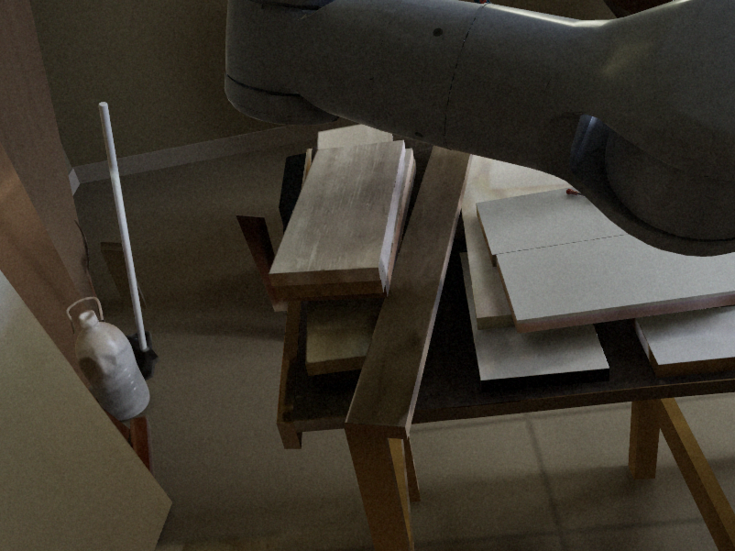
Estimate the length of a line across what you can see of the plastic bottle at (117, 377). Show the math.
Real size ≈ 35.5 cm
Edge pixels: (80, 312), (138, 414)
Size in pixels = √((138 − 80)² + (414 − 312)²) = 117 px
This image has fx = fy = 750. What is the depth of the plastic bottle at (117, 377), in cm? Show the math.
Distance from the camera = focal length × real size ÷ size in pixels = 750 × 35.5 ÷ 117 = 227.6 cm
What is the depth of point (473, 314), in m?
0.859
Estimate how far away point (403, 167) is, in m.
1.058
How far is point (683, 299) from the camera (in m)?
0.752
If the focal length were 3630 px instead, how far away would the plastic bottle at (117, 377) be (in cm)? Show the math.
Distance from the camera = focal length × real size ÷ size in pixels = 3630 × 35.5 ÷ 117 = 1101.4 cm
